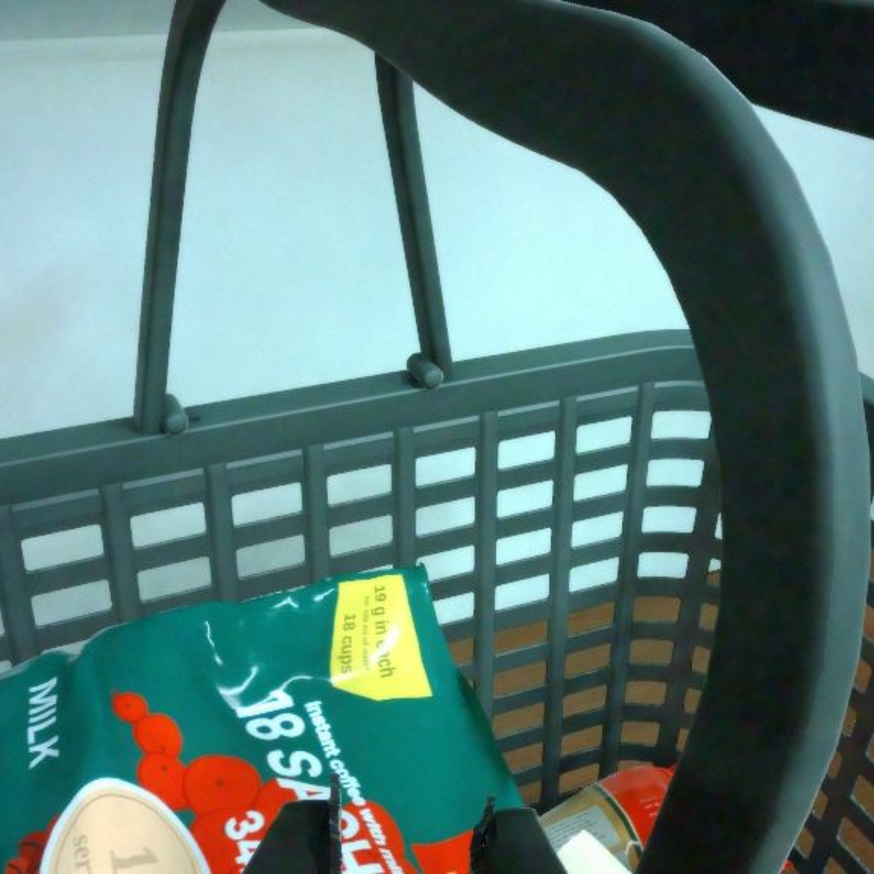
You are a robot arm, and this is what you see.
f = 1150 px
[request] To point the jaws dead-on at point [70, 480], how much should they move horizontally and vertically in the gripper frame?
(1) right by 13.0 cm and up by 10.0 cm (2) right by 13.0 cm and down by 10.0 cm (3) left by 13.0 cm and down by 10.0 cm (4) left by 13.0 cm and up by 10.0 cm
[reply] 3
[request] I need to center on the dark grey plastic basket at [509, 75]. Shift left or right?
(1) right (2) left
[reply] 1
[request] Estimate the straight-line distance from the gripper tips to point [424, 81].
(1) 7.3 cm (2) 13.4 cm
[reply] 2
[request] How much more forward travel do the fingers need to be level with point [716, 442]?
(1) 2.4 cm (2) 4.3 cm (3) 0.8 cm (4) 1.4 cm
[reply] 2
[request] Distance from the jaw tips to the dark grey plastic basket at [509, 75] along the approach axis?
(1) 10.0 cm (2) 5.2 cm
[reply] 1
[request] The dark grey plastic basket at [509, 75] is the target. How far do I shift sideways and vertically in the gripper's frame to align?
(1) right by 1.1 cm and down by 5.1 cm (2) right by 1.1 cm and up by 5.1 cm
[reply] 2
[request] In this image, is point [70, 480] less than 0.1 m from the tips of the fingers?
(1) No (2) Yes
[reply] 1
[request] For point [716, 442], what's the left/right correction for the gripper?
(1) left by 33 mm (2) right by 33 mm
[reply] 2
